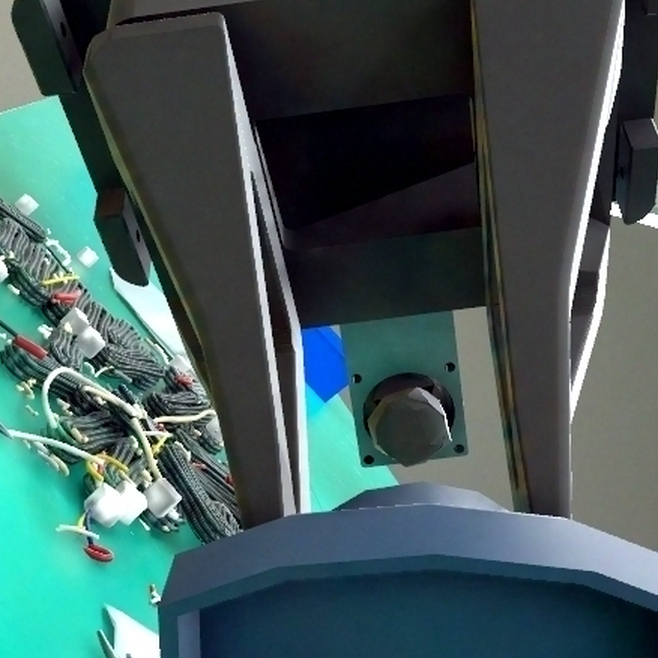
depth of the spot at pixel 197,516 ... 73.7 centimeters
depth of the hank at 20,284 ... 92.1 centimeters
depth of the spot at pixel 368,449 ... 24.8 centimeters
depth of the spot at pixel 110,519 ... 64.9 centimeters
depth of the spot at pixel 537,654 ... 10.7 centimeters
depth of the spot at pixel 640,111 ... 18.9 centimeters
